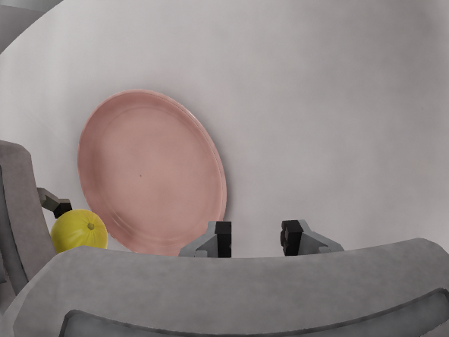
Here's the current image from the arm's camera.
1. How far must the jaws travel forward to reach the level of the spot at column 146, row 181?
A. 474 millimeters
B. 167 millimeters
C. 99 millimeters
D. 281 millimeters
C
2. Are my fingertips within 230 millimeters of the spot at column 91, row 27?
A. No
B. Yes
A
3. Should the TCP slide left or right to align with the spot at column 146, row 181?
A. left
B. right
A
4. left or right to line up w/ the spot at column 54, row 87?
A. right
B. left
B
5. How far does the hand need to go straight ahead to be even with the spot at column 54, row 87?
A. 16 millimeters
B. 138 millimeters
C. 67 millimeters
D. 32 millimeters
B
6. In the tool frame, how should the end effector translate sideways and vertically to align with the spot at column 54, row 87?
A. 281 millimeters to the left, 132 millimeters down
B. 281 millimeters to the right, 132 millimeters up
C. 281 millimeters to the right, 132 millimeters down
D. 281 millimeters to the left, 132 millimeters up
D
